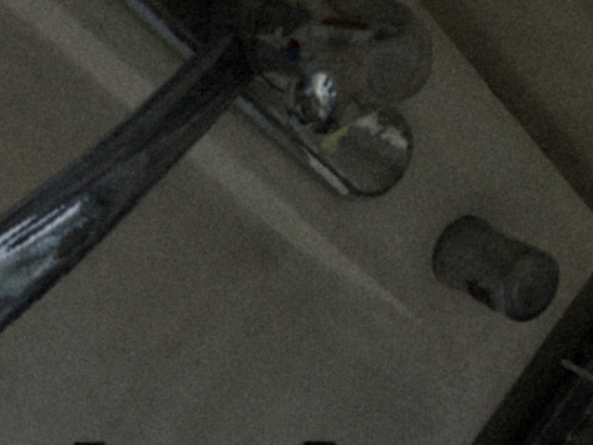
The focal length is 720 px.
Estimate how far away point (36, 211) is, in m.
0.200
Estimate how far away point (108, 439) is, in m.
0.581
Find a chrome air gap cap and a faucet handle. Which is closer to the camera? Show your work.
Chrome air gap cap: pixel (518, 290), depth ≈ 38.0 cm
Faucet handle: pixel (360, 53), depth ≈ 17.1 cm
Compare the depths: 17.1 < 38.0
Answer: faucet handle
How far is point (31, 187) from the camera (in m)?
0.523
